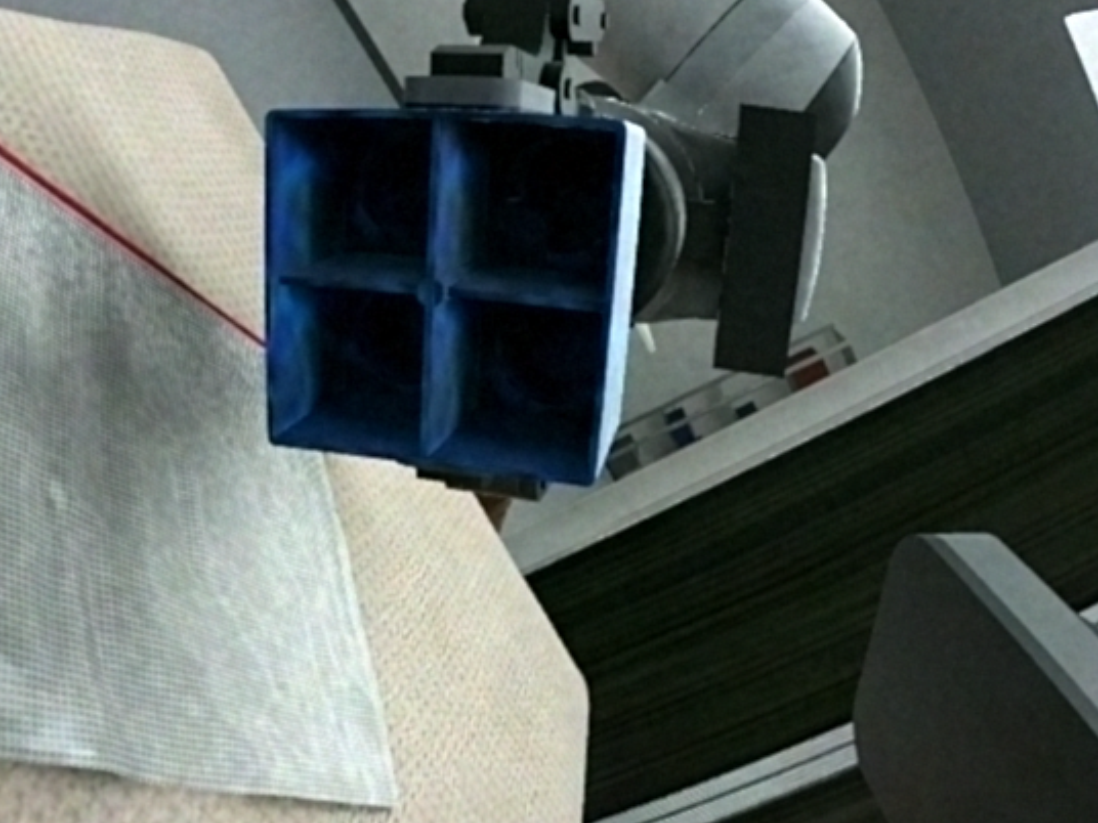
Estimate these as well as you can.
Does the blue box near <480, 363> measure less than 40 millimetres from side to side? no
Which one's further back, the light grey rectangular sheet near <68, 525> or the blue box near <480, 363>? the light grey rectangular sheet
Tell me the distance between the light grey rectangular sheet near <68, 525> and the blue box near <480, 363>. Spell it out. one hundred sixty-five millimetres
